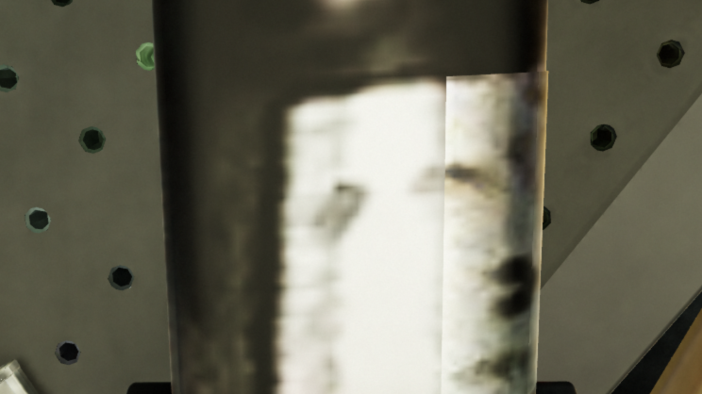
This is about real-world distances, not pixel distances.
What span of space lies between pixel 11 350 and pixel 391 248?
15.3 centimetres

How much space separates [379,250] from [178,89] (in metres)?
0.028

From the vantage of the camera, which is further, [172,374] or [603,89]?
[603,89]

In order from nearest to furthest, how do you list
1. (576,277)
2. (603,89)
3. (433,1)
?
1. (433,1)
2. (603,89)
3. (576,277)

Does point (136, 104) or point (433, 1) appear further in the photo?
point (136, 104)

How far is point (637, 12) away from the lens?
0.185m

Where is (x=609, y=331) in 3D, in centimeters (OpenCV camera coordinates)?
(7.2, 3.7, 21.2)

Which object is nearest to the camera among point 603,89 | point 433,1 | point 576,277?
point 433,1

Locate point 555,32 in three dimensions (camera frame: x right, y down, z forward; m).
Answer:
(0.049, -0.040, 0.186)

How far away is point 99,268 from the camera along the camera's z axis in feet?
0.642

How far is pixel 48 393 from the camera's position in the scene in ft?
0.661

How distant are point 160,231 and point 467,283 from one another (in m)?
0.126

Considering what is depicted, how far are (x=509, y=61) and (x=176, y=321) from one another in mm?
47

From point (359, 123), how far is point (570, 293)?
0.146m

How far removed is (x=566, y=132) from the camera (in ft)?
0.623

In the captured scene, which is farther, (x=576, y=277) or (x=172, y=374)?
(x=576, y=277)

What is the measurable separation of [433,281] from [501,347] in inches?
0.43

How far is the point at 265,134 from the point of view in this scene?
0.268ft

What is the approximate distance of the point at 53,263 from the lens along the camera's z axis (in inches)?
7.69

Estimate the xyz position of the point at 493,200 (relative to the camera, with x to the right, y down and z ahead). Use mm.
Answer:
(15, 0, 83)

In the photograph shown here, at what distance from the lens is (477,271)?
0.275 ft

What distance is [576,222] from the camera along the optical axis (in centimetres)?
19.4

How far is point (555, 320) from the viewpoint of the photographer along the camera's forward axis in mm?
211
